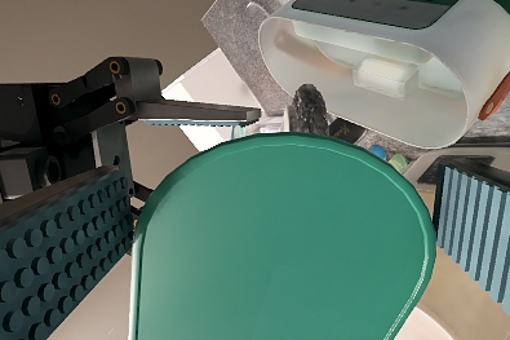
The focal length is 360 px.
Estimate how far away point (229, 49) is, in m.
0.944
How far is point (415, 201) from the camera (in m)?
0.092
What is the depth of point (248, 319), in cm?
11.8
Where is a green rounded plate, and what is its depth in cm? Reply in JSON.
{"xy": [253, 295], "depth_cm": 11.1}
